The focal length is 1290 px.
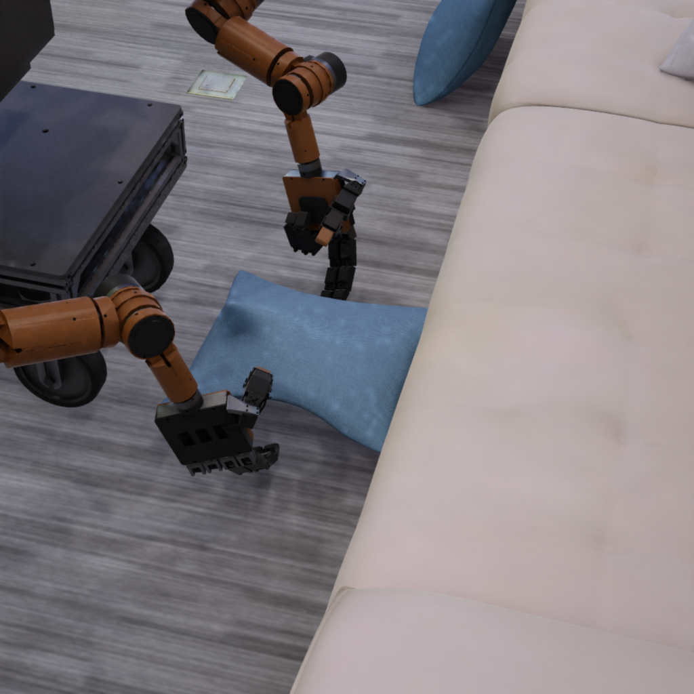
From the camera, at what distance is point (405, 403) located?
186.9 cm

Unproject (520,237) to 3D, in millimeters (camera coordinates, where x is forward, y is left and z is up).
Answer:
(2105, -284, 179)

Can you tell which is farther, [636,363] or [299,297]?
[299,297]

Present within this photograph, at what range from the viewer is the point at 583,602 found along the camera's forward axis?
5.119 ft

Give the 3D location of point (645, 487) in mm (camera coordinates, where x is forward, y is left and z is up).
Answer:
(1698, -393, -185)

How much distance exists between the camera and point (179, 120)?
2.429m

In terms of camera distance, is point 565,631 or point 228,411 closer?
point 565,631

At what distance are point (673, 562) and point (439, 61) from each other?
183.4cm

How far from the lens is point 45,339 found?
185.9cm

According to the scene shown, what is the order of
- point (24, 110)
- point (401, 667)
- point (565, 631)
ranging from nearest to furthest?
point (401, 667) → point (565, 631) → point (24, 110)

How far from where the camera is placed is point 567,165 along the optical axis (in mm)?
2266

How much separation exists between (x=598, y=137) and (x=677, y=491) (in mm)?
855

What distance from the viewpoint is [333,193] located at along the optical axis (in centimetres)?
251.0

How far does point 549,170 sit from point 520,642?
1080 mm

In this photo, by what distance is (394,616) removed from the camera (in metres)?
1.414

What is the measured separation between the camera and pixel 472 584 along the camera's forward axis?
1575 mm

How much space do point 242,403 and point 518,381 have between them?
44.5 cm
